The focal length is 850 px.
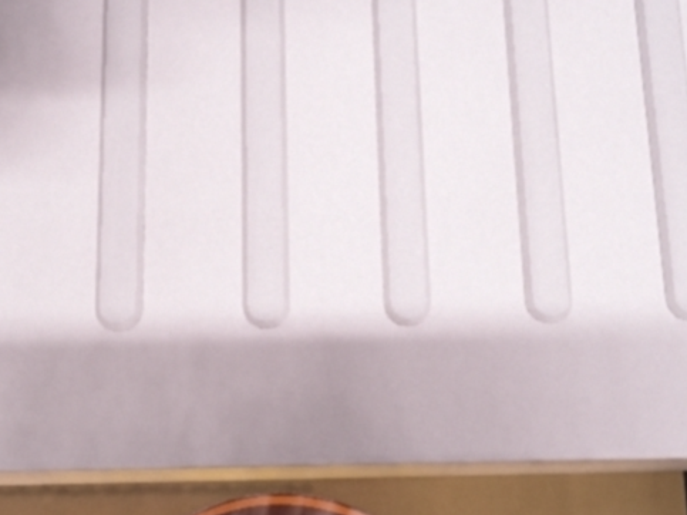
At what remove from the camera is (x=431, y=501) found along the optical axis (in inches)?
7.86

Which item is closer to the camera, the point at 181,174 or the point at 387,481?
the point at 181,174

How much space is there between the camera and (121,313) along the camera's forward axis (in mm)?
112

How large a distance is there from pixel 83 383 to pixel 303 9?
6.2cm

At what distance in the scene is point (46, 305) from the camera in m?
0.113

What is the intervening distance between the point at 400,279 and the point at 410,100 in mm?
26

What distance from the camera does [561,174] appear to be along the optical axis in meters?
0.121

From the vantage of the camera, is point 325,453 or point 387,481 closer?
point 325,453

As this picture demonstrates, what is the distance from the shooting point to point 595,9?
128 mm

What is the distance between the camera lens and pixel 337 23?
125 millimetres

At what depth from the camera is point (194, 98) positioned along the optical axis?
0.397 feet

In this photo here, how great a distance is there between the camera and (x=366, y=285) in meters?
0.116

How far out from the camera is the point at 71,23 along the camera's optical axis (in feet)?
0.402

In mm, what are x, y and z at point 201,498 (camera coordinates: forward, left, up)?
(199, 34, -57)

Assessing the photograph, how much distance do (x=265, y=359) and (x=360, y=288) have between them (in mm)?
16

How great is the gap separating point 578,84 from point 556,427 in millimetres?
49

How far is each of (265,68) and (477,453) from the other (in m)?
0.060

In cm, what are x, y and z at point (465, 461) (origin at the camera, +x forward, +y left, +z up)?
(11.1, -1.6, -2.7)

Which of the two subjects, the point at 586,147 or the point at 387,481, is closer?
the point at 586,147

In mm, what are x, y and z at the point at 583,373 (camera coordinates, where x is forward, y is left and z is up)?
(115, -32, -16)
